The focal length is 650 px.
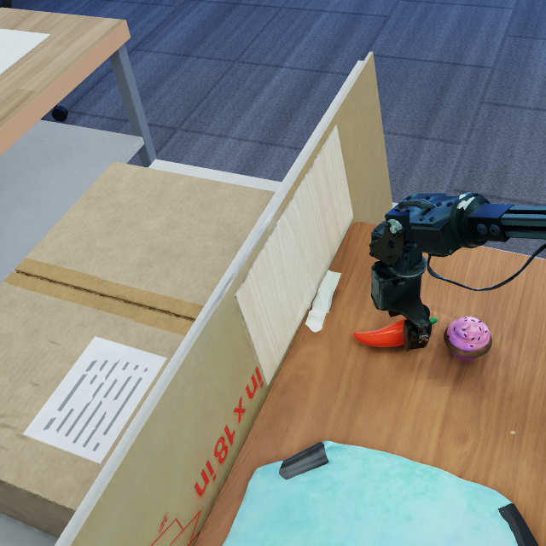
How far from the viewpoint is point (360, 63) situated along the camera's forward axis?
92.0 centimetres

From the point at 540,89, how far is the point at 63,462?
2191mm

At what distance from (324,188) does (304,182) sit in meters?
0.06

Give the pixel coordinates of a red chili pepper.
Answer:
[386, 333]

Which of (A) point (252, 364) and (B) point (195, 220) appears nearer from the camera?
(A) point (252, 364)

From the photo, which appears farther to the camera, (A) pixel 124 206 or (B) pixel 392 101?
(B) pixel 392 101

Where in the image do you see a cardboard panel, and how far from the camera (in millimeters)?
(333, 184), 833 millimeters

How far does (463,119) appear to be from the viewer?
7.358 ft

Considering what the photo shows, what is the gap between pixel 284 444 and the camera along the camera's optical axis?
68.2 cm

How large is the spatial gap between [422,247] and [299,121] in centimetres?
183.4

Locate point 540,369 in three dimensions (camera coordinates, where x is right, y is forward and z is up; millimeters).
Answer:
(291, 712, -106)

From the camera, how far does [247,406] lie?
27.27 inches

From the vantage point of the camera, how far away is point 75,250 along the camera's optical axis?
0.89 metres

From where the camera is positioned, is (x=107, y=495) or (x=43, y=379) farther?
(x=43, y=379)

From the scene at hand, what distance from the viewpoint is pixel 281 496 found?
641mm

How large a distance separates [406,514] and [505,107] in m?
1.96

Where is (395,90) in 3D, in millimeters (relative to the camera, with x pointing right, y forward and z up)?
(451, 2410, 671)

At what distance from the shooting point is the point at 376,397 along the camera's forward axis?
0.71 meters

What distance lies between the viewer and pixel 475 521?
0.60 meters
